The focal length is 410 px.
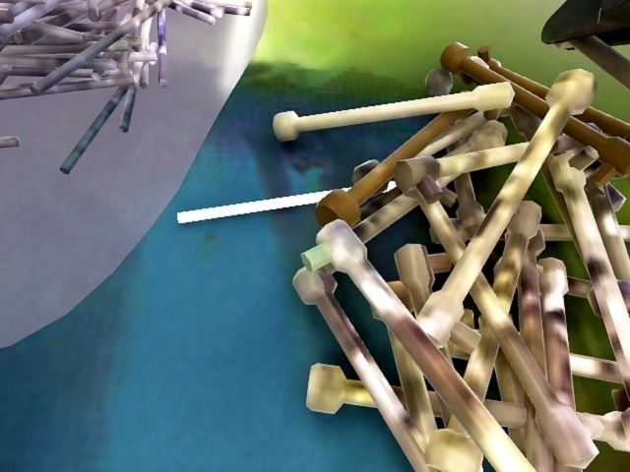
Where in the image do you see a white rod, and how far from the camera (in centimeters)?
(254, 206), 14.0 centimeters

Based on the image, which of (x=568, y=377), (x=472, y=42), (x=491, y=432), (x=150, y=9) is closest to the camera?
(x=491, y=432)

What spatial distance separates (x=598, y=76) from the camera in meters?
0.209

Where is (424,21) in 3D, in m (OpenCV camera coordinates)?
(0.060, -0.118, 0.225)

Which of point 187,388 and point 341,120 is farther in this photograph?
point 341,120

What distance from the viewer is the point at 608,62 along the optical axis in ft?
0.388

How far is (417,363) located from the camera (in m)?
0.082

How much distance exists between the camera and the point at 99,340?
11.4cm

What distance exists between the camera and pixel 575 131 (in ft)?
0.437

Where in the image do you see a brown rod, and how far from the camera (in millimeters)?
(594, 48), 124 millimeters

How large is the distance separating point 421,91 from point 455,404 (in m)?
0.151

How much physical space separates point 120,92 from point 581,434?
18.0 cm

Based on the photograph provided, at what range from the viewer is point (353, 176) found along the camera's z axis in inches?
5.16

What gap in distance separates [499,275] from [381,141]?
7.8 cm

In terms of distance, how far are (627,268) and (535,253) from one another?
0.077 ft

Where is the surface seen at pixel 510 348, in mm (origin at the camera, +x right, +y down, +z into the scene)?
(46, 26, 96)

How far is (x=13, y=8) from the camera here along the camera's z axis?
120mm

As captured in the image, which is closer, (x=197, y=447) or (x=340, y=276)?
(x=197, y=447)

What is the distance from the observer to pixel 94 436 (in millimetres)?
101
